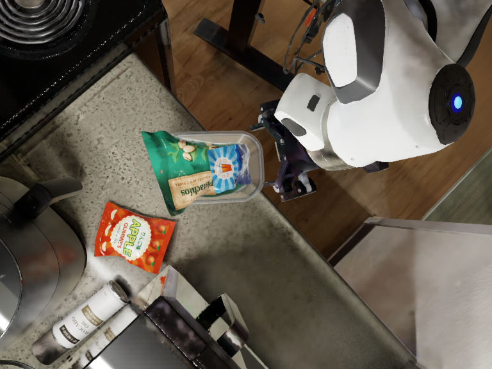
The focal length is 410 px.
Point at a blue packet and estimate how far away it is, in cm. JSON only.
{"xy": [226, 165], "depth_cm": 74.1}
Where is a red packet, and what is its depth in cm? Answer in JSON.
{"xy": [125, 237], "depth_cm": 76.1}
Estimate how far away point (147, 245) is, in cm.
76.1
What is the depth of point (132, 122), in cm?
80.2
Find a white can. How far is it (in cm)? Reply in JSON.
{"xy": [98, 309], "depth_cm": 72.7}
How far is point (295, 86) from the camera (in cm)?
47.7
